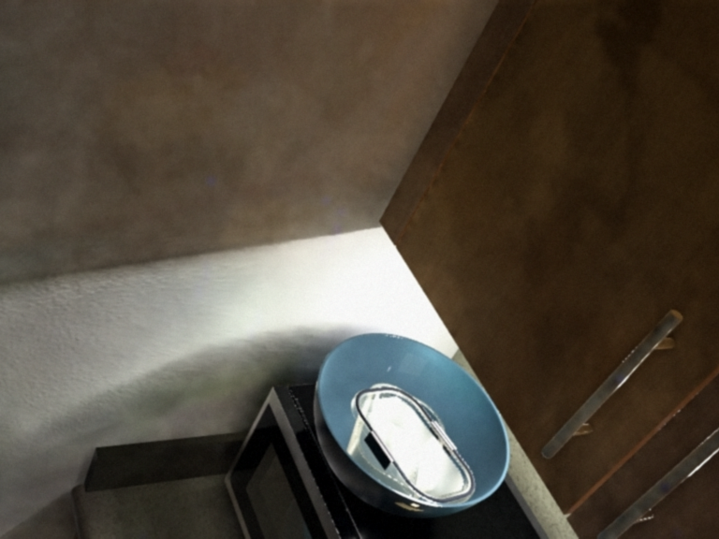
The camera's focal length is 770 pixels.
Pick the nearer of the point at (711, 484) and the point at (312, 281).
=> point at (711, 484)
What is the distance between the camera and the point at (663, 323) in mm?
=> 660
Distance of the clear lid located at (442, 479) from the lens in mm?
=> 1056
The point at (405, 166) from the clear lid located at (442, 479), distance in mm?
=> 429
camera to the point at (350, 497) distance pls
(Unit: mm)
=> 1087
